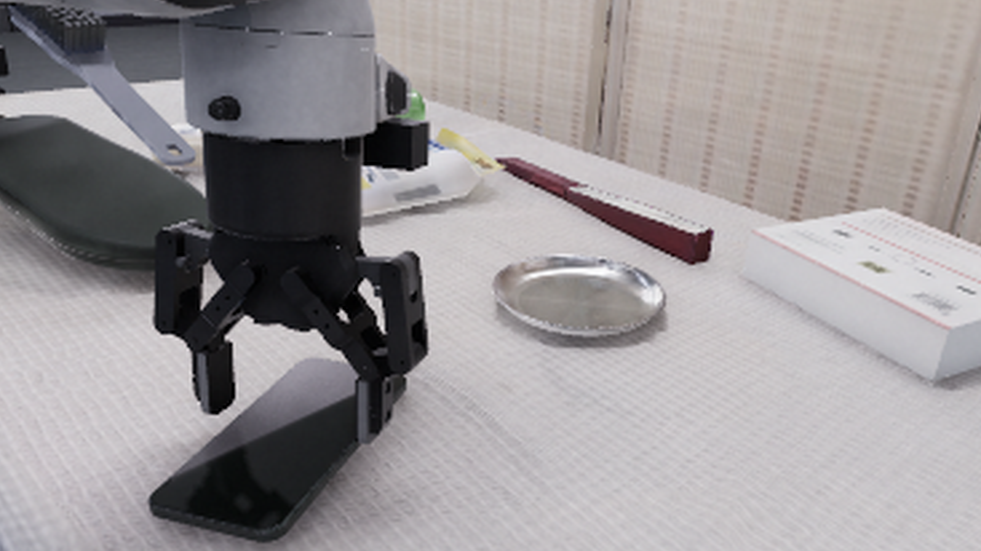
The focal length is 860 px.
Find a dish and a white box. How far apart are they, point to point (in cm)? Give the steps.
Dish: pixel (600, 306), depth ≈ 67.7 cm
White box: pixel (926, 287), depth ≈ 65.1 cm
Difference across the image ≈ 24.8 cm
Depth difference = 67.7 - 65.1 = 2.6 cm
Straight-line distance = √(difference across the image² + depth difference²) = √(24.8² + 2.6²) = 24.9 cm
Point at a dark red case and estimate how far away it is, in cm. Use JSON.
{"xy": [672, 228], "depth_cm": 78.3}
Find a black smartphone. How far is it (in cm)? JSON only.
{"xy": [303, 442], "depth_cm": 47.5}
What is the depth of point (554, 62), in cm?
122.3
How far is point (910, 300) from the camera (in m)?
0.626
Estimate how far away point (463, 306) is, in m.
0.666
